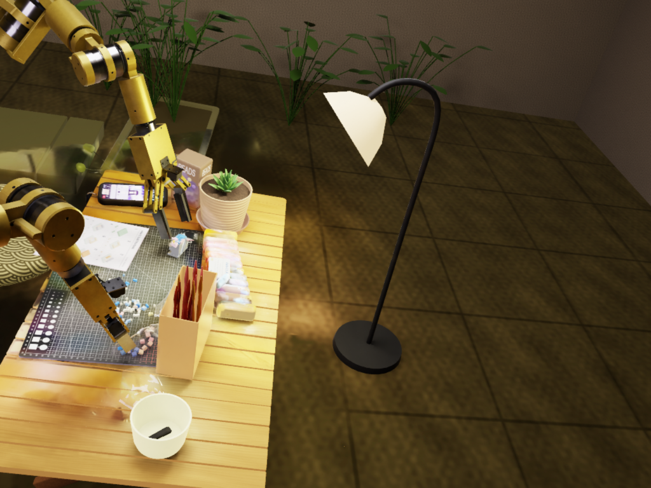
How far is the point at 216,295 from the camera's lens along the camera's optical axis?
135.3cm

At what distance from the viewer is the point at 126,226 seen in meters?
1.534

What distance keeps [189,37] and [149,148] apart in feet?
3.487

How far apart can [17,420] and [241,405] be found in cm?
36.7

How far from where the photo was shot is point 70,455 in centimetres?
103.1

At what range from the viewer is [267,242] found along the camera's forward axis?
1603 mm

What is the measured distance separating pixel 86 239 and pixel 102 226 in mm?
62

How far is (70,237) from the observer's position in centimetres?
85.6

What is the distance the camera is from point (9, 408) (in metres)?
1.080

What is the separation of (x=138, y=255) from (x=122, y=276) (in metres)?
0.084

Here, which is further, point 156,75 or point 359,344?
point 156,75

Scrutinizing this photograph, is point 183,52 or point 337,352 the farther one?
point 183,52

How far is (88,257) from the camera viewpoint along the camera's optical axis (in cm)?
141.8

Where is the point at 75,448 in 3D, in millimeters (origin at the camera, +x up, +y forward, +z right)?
(-325, 1043, -397)

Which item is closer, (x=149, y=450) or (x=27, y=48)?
(x=149, y=450)

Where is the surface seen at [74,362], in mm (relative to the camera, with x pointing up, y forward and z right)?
(-214, 1185, -452)

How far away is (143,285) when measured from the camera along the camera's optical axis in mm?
1381
